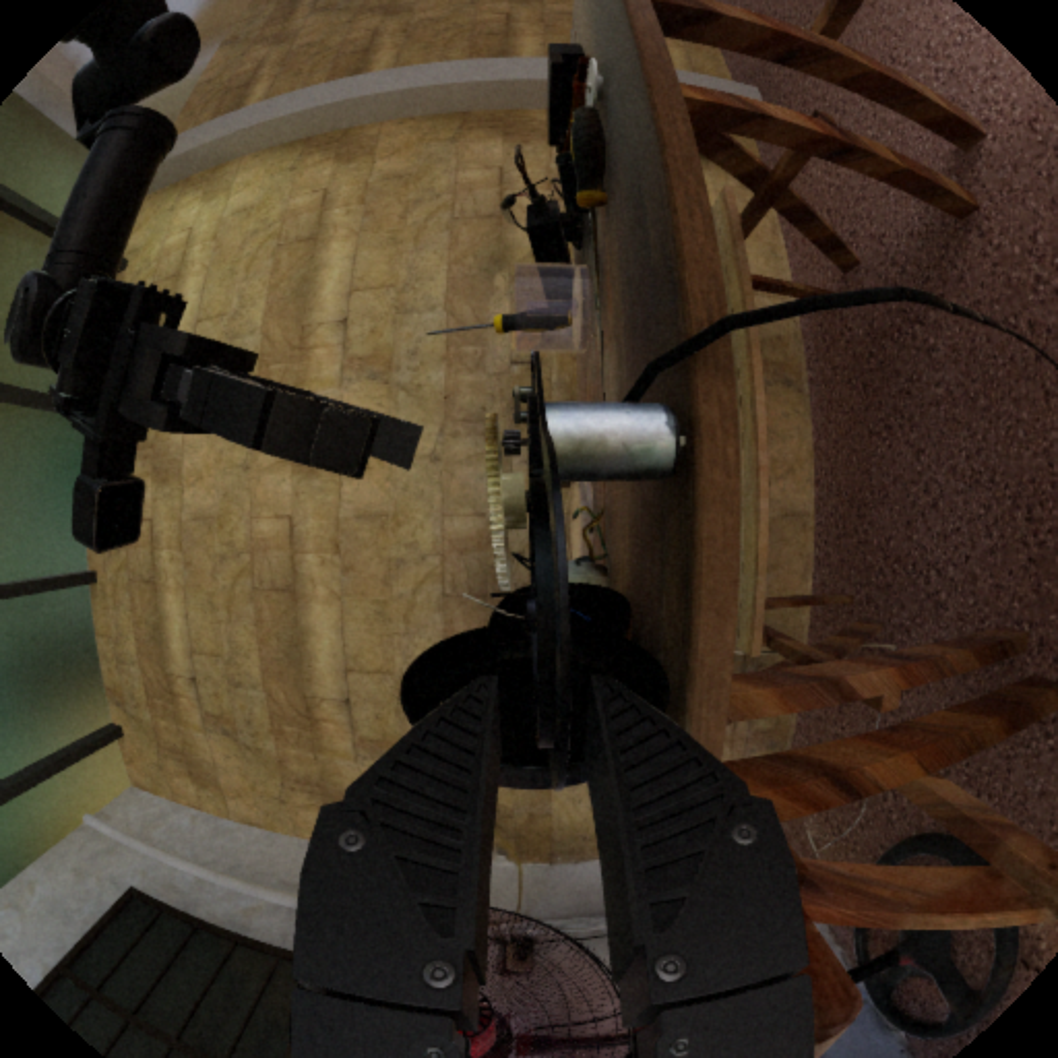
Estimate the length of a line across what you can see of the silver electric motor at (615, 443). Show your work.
Physical size ≈ 3.4 cm
Edges: (615, 403), (615, 481)
Size in pixels = 481 - 403 = 78 px
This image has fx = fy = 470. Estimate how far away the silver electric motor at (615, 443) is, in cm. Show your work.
Depth = focal length * physical size / size in pixels = 470 * 3.4 / 78 = 20.5 cm
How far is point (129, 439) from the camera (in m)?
0.217
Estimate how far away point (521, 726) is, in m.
0.219
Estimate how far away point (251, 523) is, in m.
1.204
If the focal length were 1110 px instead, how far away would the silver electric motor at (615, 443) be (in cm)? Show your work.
Depth = focal length * physical size / size in pixels = 1110 * 3.4 / 78 = 48.4 cm
